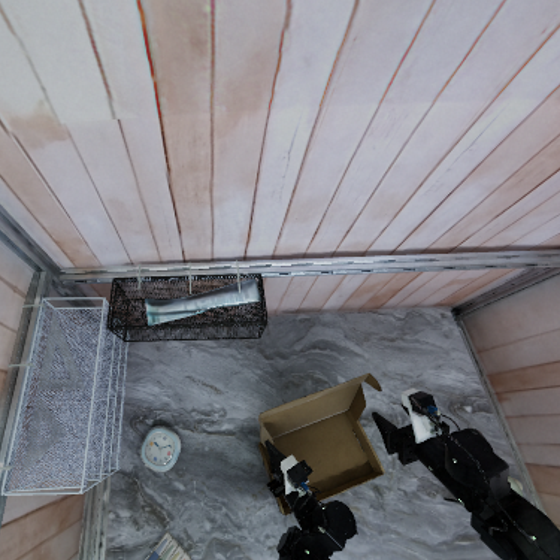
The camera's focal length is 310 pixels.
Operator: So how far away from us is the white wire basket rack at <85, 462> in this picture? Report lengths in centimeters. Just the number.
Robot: 42.4
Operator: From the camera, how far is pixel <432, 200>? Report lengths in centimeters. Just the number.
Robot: 64.9
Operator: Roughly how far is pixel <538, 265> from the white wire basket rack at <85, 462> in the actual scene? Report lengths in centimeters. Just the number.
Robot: 101.0
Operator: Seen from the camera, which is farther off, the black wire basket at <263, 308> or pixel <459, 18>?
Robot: black wire basket at <263, 308>
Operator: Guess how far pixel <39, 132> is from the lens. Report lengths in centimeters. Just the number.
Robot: 31.8
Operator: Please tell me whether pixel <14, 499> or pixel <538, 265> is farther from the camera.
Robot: pixel <538, 265>
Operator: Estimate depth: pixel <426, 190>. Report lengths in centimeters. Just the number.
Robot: 61.8
